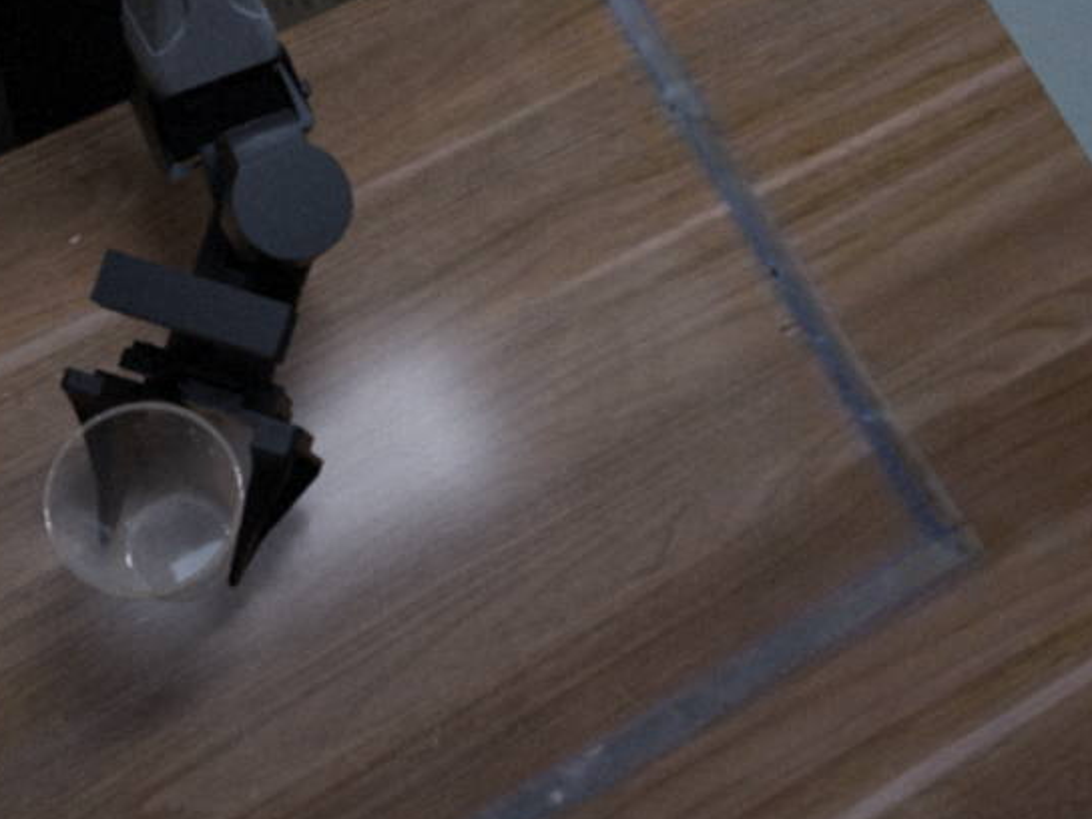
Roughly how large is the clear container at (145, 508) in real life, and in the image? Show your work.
Real span ~ 9.5 cm
Edges: (121, 599), (164, 403)
Apparent span = sqrt((164 - 121)**2 + (599 - 403)**2) = 201 px
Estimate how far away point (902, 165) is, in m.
1.19
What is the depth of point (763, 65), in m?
1.19
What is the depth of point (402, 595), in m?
1.06
